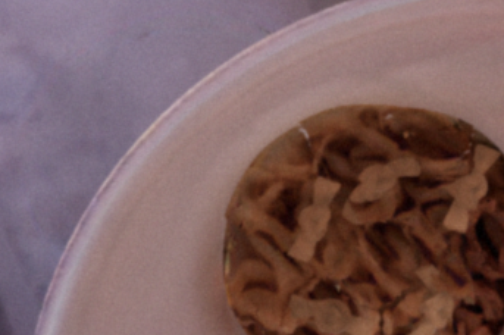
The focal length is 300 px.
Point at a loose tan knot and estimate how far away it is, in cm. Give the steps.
Position in the image: (468, 184)
Edges: (447, 227), (489, 148)
Size in pixels = √((489 − 447)² + (227 − 148)²) = 89 px
Physical size ≈ 6.7 cm
Depth = focal length × physical size ÷ size in pixels = 300 × 6.7 ÷ 89 = 22.6 cm
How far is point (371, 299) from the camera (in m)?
0.244
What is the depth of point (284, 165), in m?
0.235
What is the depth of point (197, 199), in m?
0.166
